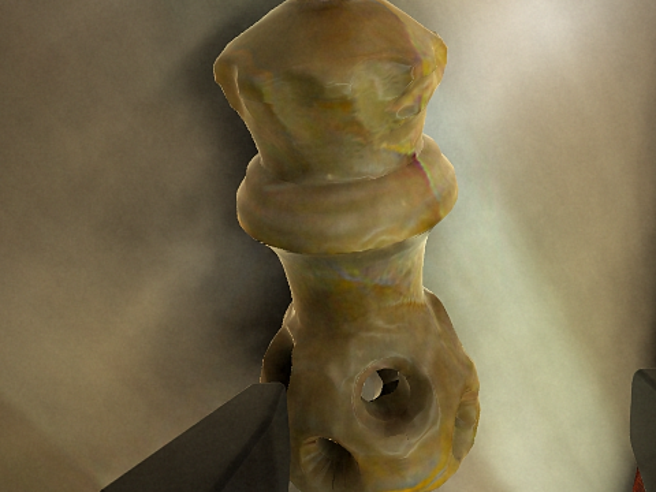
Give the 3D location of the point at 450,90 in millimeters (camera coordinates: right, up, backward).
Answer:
(18, 23, -127)

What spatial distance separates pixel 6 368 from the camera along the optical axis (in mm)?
127

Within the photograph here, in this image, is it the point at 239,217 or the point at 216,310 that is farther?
the point at 216,310

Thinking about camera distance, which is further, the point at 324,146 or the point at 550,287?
the point at 550,287

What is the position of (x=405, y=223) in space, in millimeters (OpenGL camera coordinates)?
(9, 3, -100)

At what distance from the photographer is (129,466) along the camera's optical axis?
141 millimetres

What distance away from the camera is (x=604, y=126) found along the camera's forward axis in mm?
137

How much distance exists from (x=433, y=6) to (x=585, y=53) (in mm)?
26

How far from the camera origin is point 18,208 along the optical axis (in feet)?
0.39

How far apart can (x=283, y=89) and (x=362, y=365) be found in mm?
37

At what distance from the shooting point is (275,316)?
0.447 feet

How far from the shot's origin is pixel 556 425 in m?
0.16

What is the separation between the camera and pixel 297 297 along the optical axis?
113 millimetres

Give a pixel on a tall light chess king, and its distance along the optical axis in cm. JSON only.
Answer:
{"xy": [356, 204], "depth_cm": 9.9}

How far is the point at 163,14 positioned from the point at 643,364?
109 millimetres

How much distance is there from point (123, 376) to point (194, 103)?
0.04 metres

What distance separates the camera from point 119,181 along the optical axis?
0.12 metres
